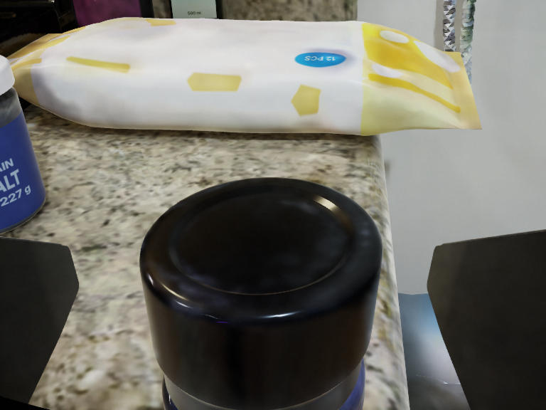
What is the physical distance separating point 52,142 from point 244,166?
5.91 inches

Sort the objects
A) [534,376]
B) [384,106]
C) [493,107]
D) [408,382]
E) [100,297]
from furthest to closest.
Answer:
1. [493,107]
2. [408,382]
3. [384,106]
4. [100,297]
5. [534,376]

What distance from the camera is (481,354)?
92mm

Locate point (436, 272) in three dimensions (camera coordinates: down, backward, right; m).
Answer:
(0.014, -0.114, 0.033)

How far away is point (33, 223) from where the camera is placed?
12.50 inches

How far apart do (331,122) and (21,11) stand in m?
0.320

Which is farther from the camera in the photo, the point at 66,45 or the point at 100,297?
the point at 66,45

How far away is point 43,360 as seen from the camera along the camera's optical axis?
10.4 cm

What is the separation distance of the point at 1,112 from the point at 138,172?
3.76 inches

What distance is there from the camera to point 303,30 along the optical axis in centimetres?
42.9

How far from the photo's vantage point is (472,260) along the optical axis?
94mm

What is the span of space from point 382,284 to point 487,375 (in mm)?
175

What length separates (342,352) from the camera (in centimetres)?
9.5

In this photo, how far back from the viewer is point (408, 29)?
605mm

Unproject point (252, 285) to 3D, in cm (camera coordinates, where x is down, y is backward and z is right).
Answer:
(1.3, -9.2, -0.3)

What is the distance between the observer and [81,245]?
0.977 ft

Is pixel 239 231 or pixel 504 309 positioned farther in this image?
pixel 239 231
